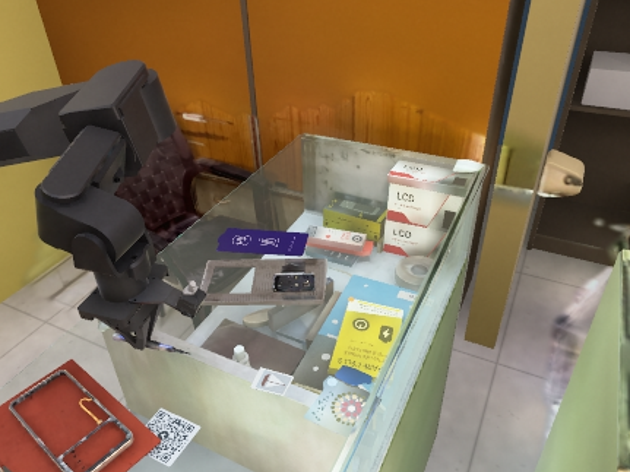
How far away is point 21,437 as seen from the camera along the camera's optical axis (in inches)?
23.79

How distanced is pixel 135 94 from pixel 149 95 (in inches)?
1.81

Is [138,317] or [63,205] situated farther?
[138,317]

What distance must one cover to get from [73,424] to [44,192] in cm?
29.1

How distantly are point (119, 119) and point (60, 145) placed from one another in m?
0.200

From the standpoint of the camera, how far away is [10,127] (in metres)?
0.734

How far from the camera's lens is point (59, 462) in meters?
0.567

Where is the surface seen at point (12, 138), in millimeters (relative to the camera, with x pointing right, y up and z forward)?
(-448, 145, 741)

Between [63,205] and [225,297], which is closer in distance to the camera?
[63,205]

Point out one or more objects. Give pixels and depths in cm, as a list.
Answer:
- red mat (29,456): 58.4 cm
- purple screen guard card (293,240): 92.6 cm
- grey perforated tray (266,278): 83.2 cm

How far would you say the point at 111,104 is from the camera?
630mm

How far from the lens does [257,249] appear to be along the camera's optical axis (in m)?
0.907

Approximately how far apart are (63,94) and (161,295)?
1.245ft

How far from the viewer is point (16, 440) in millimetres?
601

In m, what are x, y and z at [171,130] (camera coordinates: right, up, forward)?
(-0.221, 0.162, 0.777)

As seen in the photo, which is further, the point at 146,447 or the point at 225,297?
the point at 225,297

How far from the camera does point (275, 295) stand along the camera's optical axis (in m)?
0.796

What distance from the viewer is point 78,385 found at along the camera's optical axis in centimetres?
65.7
